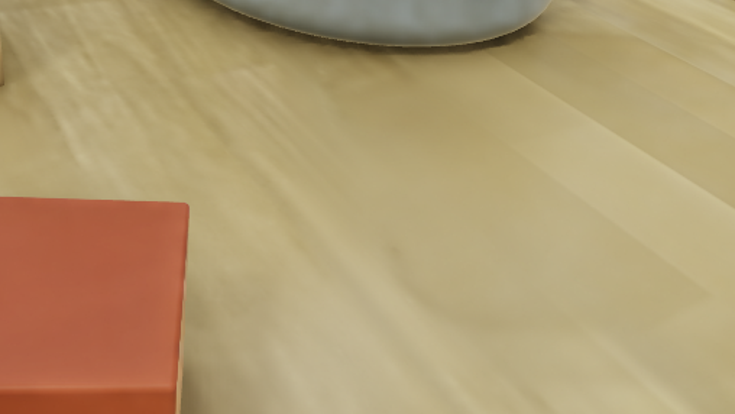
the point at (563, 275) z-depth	124 millimeters
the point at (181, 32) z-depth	173 millimeters
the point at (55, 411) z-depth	62 millimeters
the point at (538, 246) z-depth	129 millimeters
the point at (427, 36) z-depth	178 millimeters
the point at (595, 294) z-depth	121 millimeters
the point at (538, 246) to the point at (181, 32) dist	98 millimeters
